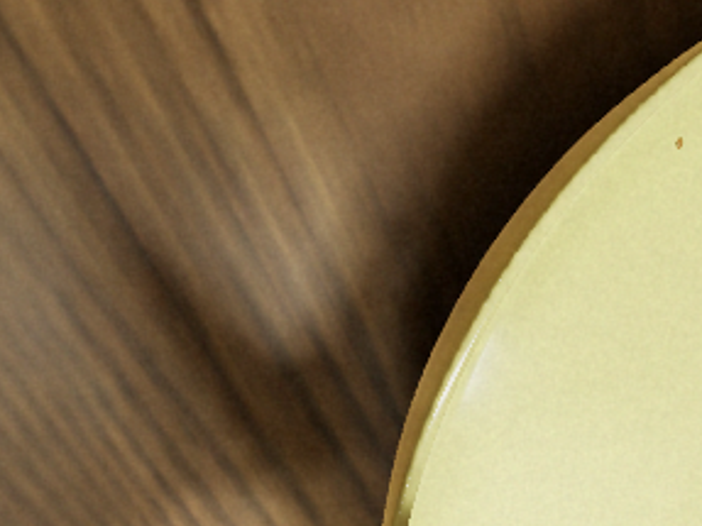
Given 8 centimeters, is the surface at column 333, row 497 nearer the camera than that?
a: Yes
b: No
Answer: b
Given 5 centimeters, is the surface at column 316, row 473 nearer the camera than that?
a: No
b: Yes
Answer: a
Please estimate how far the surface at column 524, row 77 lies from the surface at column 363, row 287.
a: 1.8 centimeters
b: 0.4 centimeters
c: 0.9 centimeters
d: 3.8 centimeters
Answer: d
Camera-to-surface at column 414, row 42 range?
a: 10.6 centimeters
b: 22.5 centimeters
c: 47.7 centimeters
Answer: a
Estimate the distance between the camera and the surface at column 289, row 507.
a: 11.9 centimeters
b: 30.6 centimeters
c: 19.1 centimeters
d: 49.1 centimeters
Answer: a
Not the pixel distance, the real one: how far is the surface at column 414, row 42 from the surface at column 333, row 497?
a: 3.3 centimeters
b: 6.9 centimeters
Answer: b
